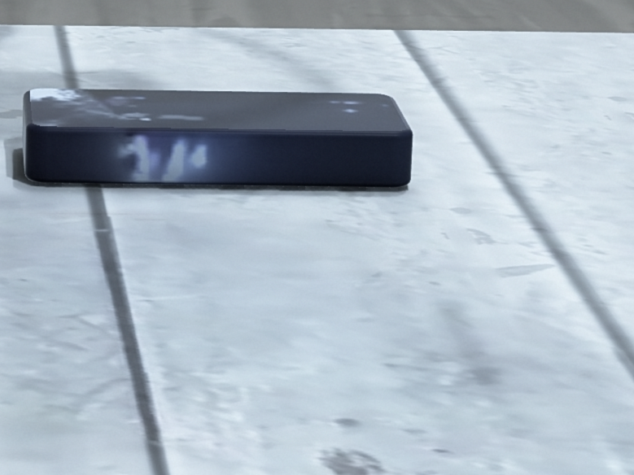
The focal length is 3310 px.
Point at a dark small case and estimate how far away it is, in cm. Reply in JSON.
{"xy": [51, 119], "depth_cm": 73.9}
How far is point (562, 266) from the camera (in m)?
0.682
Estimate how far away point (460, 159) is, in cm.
76.9
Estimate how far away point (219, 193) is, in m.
0.733
